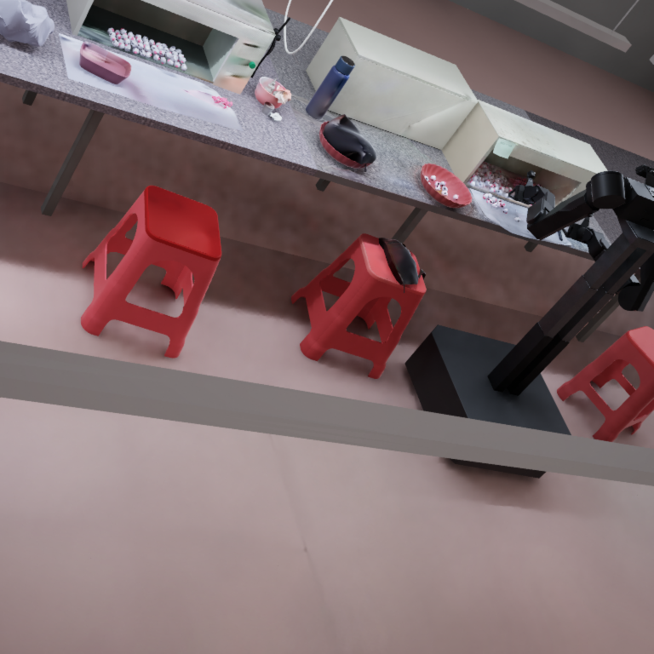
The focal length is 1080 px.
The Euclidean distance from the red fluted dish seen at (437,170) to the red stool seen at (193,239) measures 4.2 feet.
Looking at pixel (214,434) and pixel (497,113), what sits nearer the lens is pixel (214,434).
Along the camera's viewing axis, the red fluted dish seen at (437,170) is 15.1 feet out.
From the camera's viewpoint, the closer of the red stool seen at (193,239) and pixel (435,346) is the red stool seen at (193,239).
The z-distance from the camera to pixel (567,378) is 18.2 feet.
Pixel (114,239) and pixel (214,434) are 2.8 feet apart.
